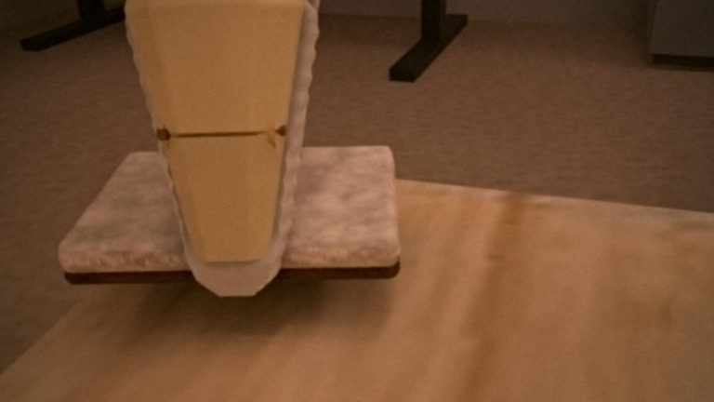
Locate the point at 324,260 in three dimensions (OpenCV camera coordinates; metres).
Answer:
(-0.010, 0.018, 0.199)

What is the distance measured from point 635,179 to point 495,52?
86.0 centimetres

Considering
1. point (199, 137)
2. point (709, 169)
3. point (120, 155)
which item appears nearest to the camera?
point (199, 137)

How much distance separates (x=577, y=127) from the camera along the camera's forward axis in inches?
57.32

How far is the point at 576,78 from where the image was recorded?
174.6cm

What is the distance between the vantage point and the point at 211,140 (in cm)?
17.5

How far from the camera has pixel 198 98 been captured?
172 millimetres

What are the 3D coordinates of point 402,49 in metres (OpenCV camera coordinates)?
(0.140, -0.469, 2.050)

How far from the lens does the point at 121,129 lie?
1.555m

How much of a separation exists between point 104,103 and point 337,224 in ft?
5.479

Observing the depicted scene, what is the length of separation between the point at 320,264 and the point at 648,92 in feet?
5.360

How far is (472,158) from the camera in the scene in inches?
52.72

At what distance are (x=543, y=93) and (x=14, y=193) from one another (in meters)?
1.220

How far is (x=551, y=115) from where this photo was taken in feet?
5.000

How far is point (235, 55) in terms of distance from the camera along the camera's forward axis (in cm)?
16.9

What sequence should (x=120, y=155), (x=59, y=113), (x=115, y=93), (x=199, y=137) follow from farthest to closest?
(x=115, y=93) → (x=59, y=113) → (x=120, y=155) → (x=199, y=137)

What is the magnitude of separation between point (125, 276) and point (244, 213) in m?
0.050

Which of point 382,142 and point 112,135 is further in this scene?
point 112,135

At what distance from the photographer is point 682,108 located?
153.2cm

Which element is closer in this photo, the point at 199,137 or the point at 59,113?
the point at 199,137

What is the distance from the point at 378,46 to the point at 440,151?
32.08 inches

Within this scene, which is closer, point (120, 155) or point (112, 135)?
point (120, 155)

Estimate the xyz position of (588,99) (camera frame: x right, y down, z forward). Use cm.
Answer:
(56.5, -24.8, 160.9)
